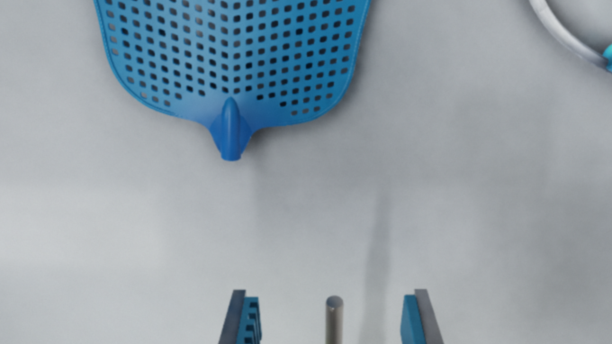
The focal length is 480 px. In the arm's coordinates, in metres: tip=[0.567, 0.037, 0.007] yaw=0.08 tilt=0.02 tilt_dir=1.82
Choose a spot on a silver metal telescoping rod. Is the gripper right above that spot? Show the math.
Silver metal telescoping rod: at (334, 321)
Where the gripper would land: (328, 180)
Offset right in the image ~ 0.001 m
Offset up in the image ~ -0.013 m
Image right, in the arm's axes = (cos(yaw), sin(yaw)) = (cos(0.08), sin(0.08)) = (0.997, 0.080)
Image up, in the arm's axes = (-sin(yaw), cos(yaw)) = (-0.080, 0.997)
Move = offset right * image right + offset up * image up = 0.001 * (0.997, 0.080) + (-0.013) * (-0.080, 0.997) = (0.002, -0.013) m
Goal = tip + move = (0.567, 0.037) + (0.002, -0.013) = (0.569, 0.024) m
Distance to move = sqrt(0.002**2 + (-0.013)**2) = 0.013 m
Lined up (within 0.02 m)? 0.013 < 0.02, so yes
